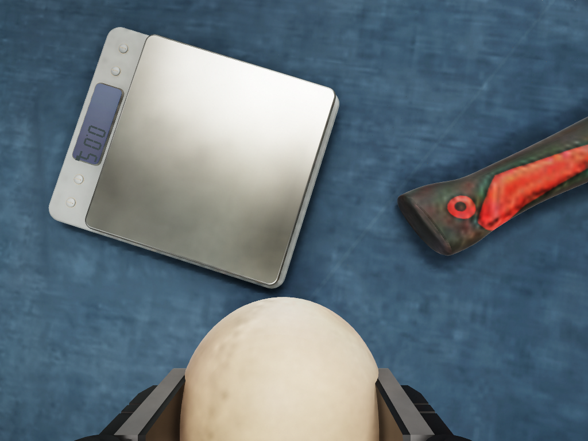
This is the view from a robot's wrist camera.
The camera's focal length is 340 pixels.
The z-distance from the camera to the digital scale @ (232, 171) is 16.1 cm.
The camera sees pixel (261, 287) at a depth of 17.5 cm.
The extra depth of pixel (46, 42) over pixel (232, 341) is 9.1 cm.
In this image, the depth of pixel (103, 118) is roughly 16.9 cm.
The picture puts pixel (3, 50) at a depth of 18.1 cm.
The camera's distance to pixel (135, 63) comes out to 17.1 cm.
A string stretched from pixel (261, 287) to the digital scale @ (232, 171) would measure 6.2 cm.
